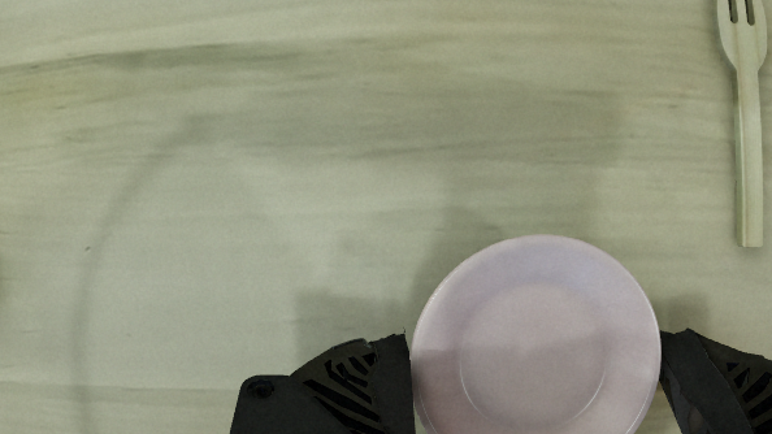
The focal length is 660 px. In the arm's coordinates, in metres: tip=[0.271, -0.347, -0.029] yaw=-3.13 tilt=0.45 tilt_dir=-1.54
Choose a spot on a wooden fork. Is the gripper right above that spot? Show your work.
Wooden fork: pixel (741, 42)
Spot straight below the gripper: (507, 304)
Offset right in the picture ≈ 0.098 m
Offset up in the picture ≈ 0.109 m
Picture right, in the arm's axes = (cos(yaw), sin(yaw)) = (cos(-3.13), sin(-3.13)) = (-1.000, -0.012)
Picture up, in the arm's axes = (-sin(yaw), cos(yaw)) = (0.012, -1.000)
Move = offset right · picture right + offset up · picture up = 0.098 · (-1.000, -0.012) + 0.109 · (0.012, -1.000) = (-0.097, -0.110) m
New position = tip + move = (0.271, -0.347) + (-0.097, -0.110) = (0.174, -0.457) m
Length of the move = √((-0.097)² + (-0.110)²) = 0.147 m
Lined up (within 0.02 m)? 0.147 ≥ 0.02, so no
